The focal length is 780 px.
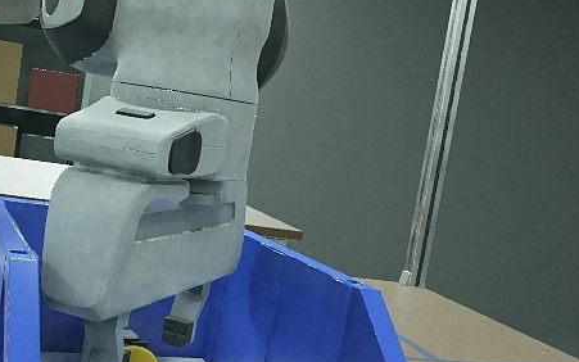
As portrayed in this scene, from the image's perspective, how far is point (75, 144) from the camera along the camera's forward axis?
0.390 m

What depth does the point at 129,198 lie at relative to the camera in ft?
1.241

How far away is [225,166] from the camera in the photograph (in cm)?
44.0

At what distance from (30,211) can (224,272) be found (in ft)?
0.519

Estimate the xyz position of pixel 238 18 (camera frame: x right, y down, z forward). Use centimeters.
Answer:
(-2.8, -8.9, 42.9)

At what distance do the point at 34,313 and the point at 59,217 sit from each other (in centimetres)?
5.9

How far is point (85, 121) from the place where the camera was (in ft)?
1.297

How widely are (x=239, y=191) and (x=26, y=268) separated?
20.2 cm

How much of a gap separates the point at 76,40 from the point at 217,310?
253 millimetres

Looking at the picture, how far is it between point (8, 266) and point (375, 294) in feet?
0.663

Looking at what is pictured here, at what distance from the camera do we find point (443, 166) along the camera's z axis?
4.535 feet

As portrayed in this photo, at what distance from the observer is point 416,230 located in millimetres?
1389

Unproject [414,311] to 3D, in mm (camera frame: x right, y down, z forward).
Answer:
(184, 193, 1158)

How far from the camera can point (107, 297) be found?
1.238 ft

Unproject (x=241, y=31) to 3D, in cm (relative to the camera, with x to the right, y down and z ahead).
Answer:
(-2.7, -8.3, 43.4)

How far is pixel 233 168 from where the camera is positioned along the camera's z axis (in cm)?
44.6

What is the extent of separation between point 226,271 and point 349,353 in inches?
5.10

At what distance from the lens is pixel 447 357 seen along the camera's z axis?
90.8 centimetres
